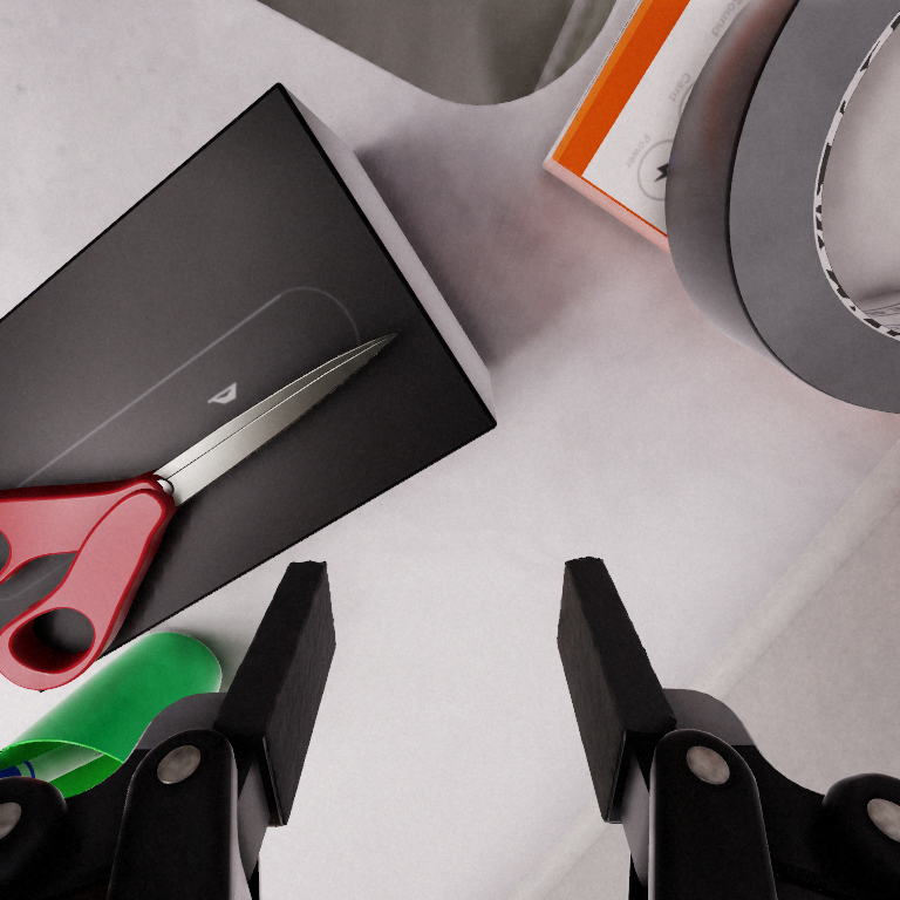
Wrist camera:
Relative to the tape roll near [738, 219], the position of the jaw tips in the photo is lower.
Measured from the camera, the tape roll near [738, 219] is 11.1 cm away.
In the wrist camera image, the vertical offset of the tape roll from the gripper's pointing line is 7.7 cm up.
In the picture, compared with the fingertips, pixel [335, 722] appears lower.
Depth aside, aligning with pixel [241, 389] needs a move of 5.9 cm left and 3.3 cm up.
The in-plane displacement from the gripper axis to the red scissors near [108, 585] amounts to 10.5 cm left and 2.7 cm down.
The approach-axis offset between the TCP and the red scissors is 3.7 cm.
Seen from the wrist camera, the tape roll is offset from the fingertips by 6.4 cm right.
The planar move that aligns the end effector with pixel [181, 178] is 6.6 cm left and 8.6 cm up.
